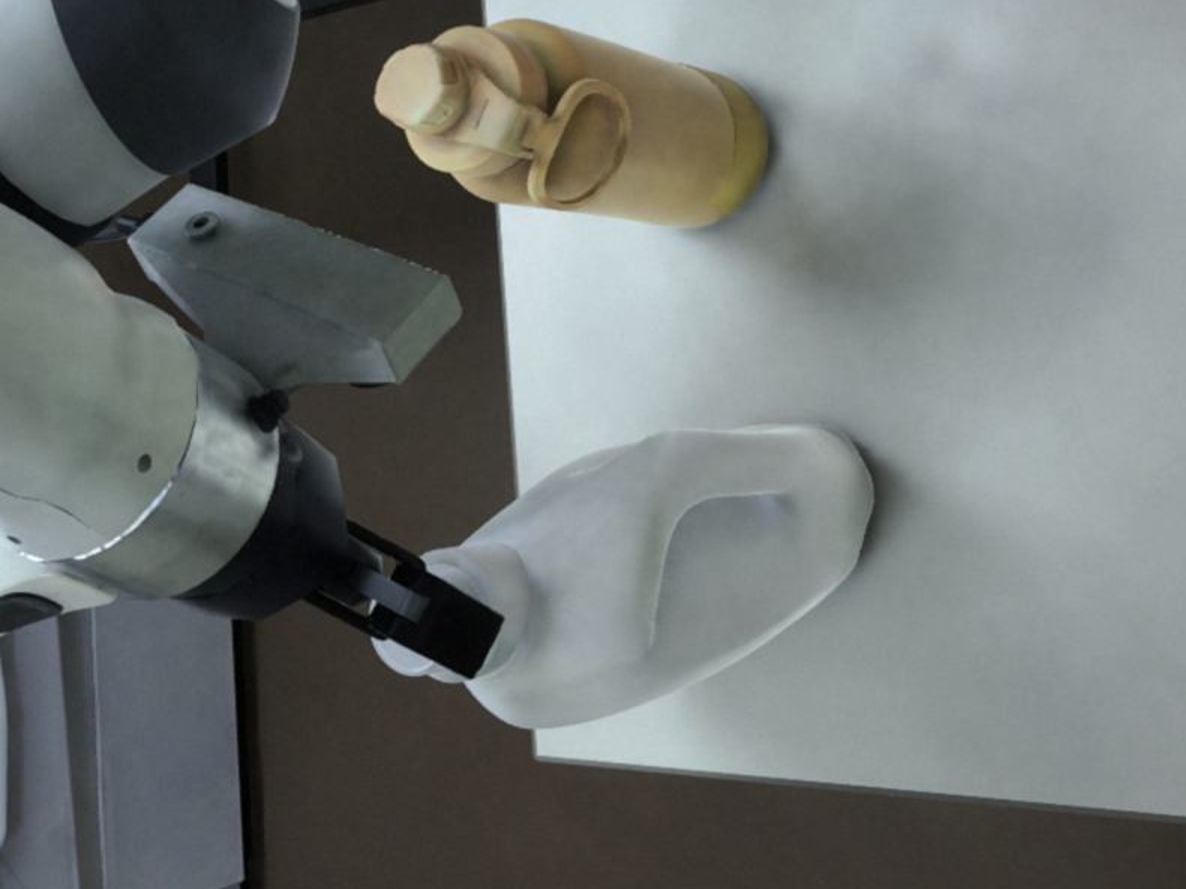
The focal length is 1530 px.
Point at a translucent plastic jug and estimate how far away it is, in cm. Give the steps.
Pixel: (594, 624)
Endpoints: (599, 449), (692, 683)
Size in the image = √((692 - 599)² + (683 - 449)²) = 252 px
Actual size ≈ 11.9 cm
Depth = focal length · actual size / size in the image = 1530 · 11.9 / 252 = 72.2 cm
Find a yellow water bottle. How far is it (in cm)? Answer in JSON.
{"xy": [581, 128], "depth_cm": 72.8}
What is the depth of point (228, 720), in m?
2.32
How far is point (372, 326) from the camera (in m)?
0.50
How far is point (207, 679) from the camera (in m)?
2.30
